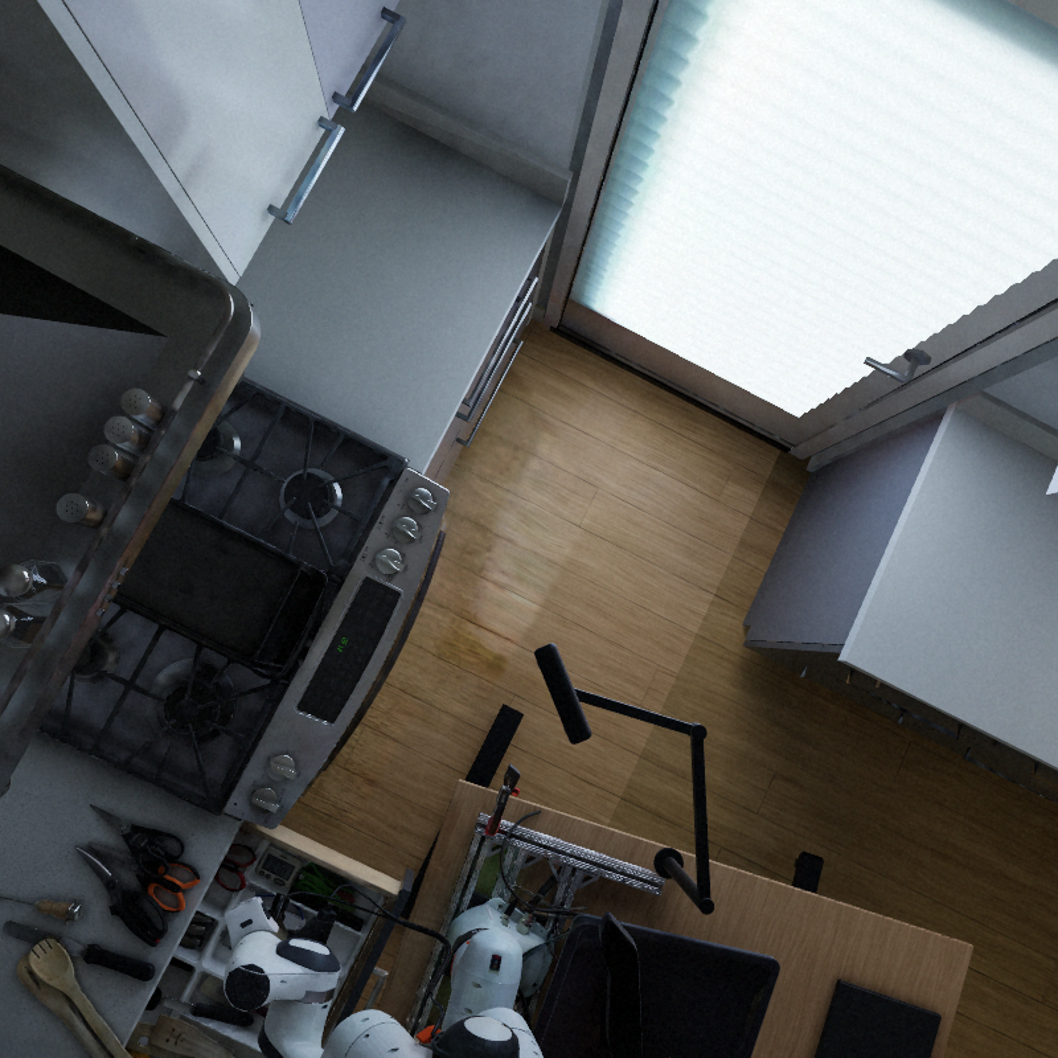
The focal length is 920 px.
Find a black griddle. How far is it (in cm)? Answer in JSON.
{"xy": [279, 614], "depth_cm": 179.6}
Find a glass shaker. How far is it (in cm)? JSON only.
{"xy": [27, 623], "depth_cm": 97.7}
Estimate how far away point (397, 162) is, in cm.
197.7
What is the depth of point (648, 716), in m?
1.697
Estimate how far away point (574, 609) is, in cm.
282.3
